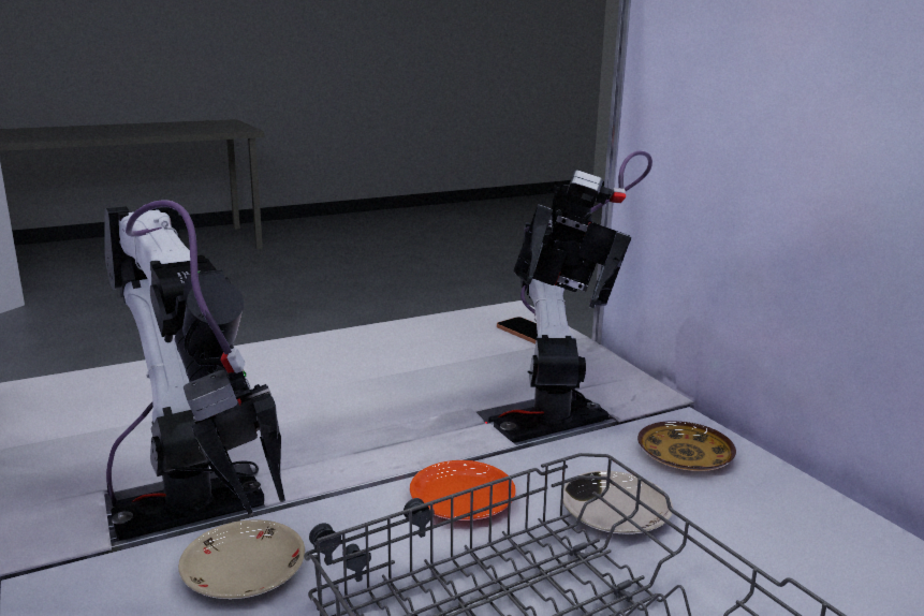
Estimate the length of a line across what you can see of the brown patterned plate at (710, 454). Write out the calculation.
Physical size ≈ 15.1 cm
Opposite edges: (637, 438), (736, 452)
Apparent size = √((736 - 637)² + (452 - 438)²) = 100 px
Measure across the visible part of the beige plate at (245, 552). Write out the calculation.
Physical size ≈ 15.2 cm
Opposite edges: (179, 571), (304, 546)
Apparent size = √((304 - 179)² + (571 - 546)²) = 127 px
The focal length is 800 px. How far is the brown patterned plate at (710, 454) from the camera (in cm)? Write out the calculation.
Depth = focal length × physical size / apparent size = 800 × 15.1 / 100 = 120.8 cm
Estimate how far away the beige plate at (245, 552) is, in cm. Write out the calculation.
Depth = focal length × physical size / apparent size = 800 × 15.2 / 127 = 95.7 cm
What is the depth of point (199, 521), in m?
1.105
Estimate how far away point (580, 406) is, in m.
1.396
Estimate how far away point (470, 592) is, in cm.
95.4
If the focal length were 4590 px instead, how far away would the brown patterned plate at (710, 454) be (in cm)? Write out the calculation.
Depth = focal length × physical size / apparent size = 4590 × 15.1 / 100 = 693.1 cm
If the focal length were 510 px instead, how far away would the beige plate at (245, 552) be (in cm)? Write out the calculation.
Depth = focal length × physical size / apparent size = 510 × 15.2 / 127 = 61.0 cm
